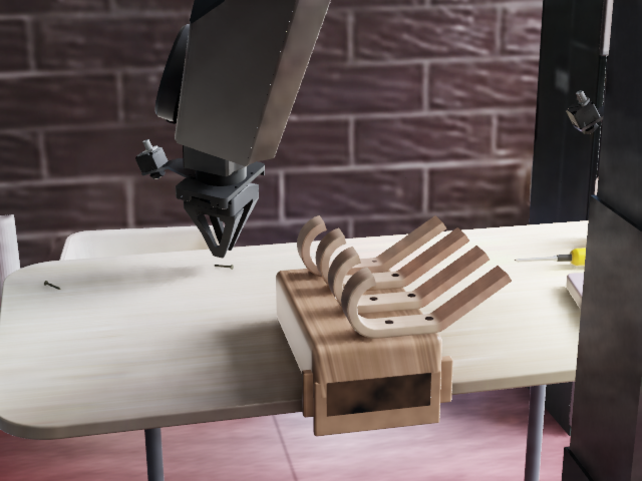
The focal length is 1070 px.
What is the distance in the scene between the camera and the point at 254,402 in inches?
37.35

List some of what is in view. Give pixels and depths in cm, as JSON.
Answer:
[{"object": "brown wooden block", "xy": [344, 367], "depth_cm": 93.5}, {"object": "curved wooden hook", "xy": [397, 282], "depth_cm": 104.8}]

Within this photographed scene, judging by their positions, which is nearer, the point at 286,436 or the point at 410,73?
the point at 286,436

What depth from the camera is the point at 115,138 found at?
2131mm

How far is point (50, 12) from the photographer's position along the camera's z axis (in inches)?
79.77

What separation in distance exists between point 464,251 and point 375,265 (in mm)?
258

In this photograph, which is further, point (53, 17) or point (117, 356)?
point (53, 17)

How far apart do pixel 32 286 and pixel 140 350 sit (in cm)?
22.8

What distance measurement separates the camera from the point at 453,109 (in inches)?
89.02

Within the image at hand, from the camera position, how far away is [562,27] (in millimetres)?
1713

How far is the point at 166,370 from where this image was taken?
3.313 ft

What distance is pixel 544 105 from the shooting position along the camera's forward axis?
5.924 feet

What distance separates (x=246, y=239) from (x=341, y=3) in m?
0.528

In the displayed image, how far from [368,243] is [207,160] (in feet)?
0.900

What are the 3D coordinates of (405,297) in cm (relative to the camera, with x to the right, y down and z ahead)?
(8.0, 5.3, 100.6)

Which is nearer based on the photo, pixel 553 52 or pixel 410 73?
pixel 553 52

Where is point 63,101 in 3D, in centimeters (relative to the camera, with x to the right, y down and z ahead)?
(-50.3, -27.1, 208.6)

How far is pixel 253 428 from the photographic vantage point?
1.841 m
